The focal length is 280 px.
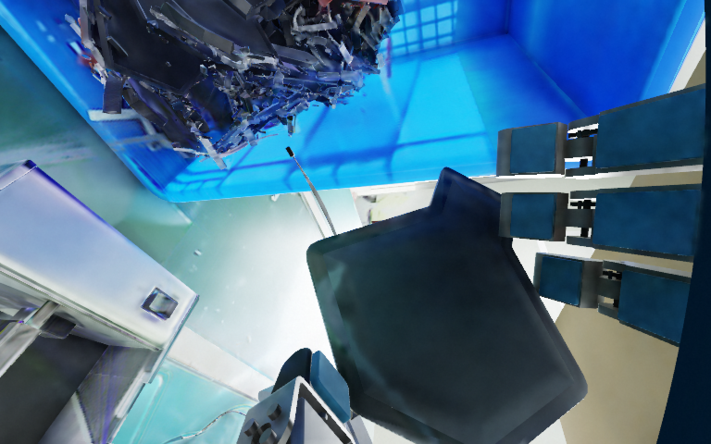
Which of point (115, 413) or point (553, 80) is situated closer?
point (115, 413)

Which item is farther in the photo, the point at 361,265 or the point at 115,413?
the point at 115,413

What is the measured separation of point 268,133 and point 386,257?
1.026ft

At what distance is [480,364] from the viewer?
5.13 inches

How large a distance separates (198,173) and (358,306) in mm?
316

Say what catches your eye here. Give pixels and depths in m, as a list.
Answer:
- black plate (460, 343): 0.132 m

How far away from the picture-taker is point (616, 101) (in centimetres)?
20.4

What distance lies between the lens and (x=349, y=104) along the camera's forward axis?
0.388m

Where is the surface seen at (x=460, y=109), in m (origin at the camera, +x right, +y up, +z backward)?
(0.114, 0.122, -0.303)

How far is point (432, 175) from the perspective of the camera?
250 millimetres

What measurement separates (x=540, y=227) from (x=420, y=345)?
82mm

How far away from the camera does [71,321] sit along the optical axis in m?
0.169

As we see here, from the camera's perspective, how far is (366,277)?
136 mm

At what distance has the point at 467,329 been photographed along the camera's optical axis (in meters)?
0.136

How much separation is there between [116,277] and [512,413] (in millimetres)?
218

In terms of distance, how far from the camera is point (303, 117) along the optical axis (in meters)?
0.399

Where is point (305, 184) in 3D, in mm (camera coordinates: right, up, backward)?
(-51, 38, -285)
